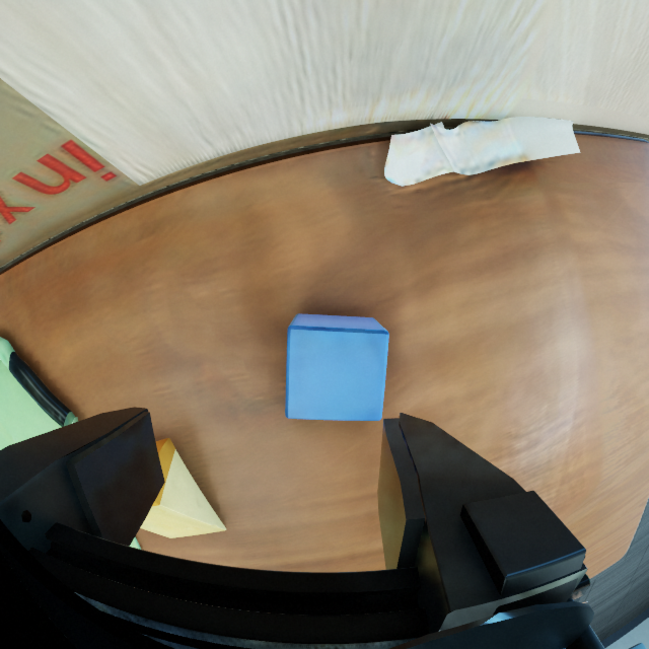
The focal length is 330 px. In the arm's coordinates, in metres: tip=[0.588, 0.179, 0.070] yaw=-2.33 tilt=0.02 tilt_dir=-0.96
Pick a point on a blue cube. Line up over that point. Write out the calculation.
Blue cube: at (340, 366)
Spot straight below the gripper: (287, 376)
Offset right in the picture ≈ 0.018 m
Offset up in the picture ≈ 0.013 m
Picture right, in the arm's axes = (cos(yaw), sin(yaw)) = (cos(-2.33), sin(-2.33)) = (-0.688, -0.725)
Picture up, in the arm's axes = (-sin(yaw), cos(yaw)) = (0.725, -0.688)
Move = offset right * picture right + offset up * picture up = 0.018 * (-0.688, -0.725) + 0.013 * (0.725, -0.688) = (-0.003, -0.022) m
Target = tip + move = (0.588, 0.179) + (-0.003, -0.022) = (0.585, 0.157) m
Length of the move = sqrt((-0.003)^2 + (-0.022)^2) = 0.022 m
Lined up already (within 0.02 m)? 0.022 >= 0.02, so no
